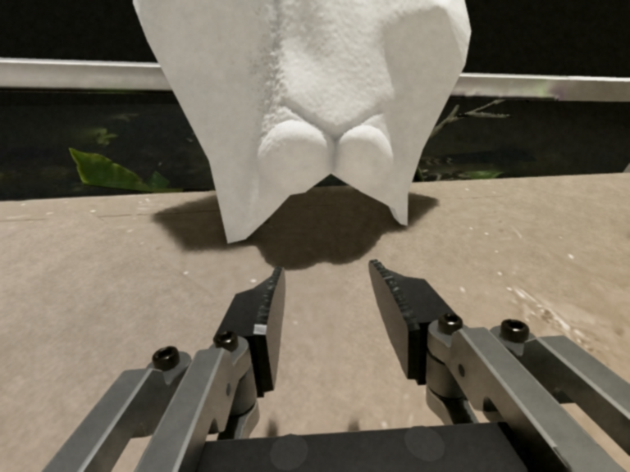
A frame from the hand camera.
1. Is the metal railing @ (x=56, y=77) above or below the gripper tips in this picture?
above
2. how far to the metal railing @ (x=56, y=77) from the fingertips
34.2 cm
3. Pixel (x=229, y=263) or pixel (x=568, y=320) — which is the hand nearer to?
pixel (x=229, y=263)
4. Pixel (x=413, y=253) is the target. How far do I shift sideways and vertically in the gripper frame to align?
right 9.0 cm; down 3.8 cm
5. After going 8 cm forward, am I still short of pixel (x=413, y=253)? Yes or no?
yes
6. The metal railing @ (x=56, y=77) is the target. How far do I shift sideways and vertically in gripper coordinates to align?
left 25.1 cm; up 12.3 cm
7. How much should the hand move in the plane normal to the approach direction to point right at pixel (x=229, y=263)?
left 7.8 cm; down 4.0 cm
